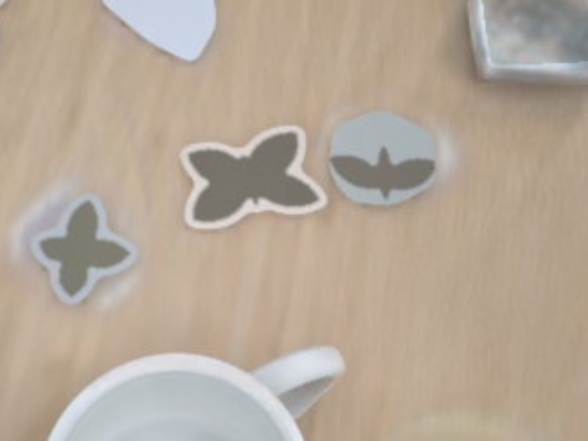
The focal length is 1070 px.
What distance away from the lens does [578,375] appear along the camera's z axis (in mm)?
498

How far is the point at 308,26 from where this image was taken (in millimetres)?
562

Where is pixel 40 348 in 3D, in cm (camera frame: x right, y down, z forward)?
(-11.3, 5.7, 47.2)

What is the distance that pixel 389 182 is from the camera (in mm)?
526

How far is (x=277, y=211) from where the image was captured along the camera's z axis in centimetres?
51.2

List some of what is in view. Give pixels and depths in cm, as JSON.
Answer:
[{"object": "dark grey sticker", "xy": [267, 171], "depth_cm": 52.0}, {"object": "grey green sticker", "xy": [65, 256], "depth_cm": 48.9}, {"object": "small grey box", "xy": [545, 36], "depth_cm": 55.4}]

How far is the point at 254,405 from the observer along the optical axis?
0.373m

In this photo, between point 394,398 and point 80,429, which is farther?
point 394,398

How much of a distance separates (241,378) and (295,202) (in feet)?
0.524

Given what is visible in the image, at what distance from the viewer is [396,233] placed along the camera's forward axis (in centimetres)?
51.7

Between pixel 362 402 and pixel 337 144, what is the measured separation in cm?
12.9

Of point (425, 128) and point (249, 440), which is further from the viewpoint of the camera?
point (425, 128)

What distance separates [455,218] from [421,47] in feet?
0.321

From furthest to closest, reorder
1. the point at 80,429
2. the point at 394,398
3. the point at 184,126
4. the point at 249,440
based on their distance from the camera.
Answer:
the point at 184,126
the point at 394,398
the point at 249,440
the point at 80,429

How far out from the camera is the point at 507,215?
0.529 metres

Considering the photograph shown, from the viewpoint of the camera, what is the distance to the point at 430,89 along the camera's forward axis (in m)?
0.554

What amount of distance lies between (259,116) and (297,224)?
61mm

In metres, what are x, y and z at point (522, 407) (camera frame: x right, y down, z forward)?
(0.104, 0.085, 0.488)
